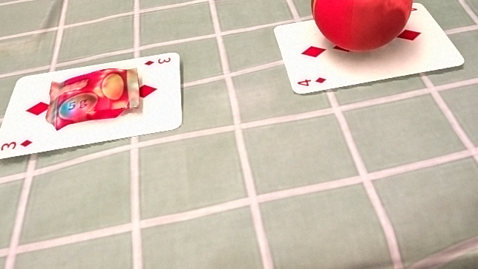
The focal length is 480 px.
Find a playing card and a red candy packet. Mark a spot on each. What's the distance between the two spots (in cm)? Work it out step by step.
Playing card: pixel (34, 91), depth ≈ 24.6 cm
Red candy packet: pixel (70, 100), depth ≈ 23.0 cm
Offset in the image plane ≈ 2.5 cm
Depth offset = 24.6 - 23.0 = 1.6 cm
Distance = √(offset in the image plane² + depth offset²) = √(2.5² + 1.6²) = 3.0 cm
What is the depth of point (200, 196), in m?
0.194
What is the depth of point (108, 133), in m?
0.220
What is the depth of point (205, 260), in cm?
17.8
